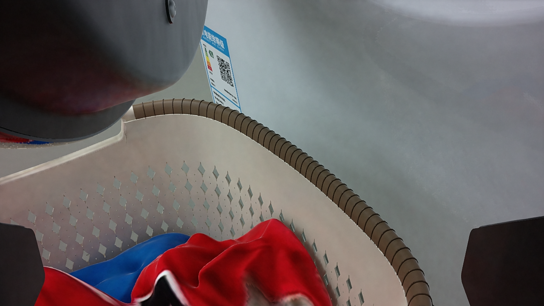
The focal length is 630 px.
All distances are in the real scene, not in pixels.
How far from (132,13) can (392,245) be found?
0.18 m

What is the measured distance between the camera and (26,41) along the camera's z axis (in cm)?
12.9

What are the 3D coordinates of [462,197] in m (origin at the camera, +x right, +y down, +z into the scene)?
(0.106, 0.025, 0.348)

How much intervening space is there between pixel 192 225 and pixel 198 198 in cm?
2.5

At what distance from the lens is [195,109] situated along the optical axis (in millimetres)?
441

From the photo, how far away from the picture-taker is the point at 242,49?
1.752ft

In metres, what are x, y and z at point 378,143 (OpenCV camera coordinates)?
(0.068, -0.006, 0.402)

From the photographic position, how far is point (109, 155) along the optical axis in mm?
451

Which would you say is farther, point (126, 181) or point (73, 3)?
point (126, 181)

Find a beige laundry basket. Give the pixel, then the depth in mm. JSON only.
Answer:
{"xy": [186, 128], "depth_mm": 451}

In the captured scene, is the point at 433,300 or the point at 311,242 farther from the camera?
the point at 433,300

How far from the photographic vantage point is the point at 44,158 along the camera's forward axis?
0.70m

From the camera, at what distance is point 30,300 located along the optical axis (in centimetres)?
10.6

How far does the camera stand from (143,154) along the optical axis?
0.46m

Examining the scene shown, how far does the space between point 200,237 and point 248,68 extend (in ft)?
0.59

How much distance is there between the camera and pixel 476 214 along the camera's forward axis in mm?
343

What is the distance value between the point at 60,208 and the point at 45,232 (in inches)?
0.78

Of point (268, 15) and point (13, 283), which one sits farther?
point (268, 15)
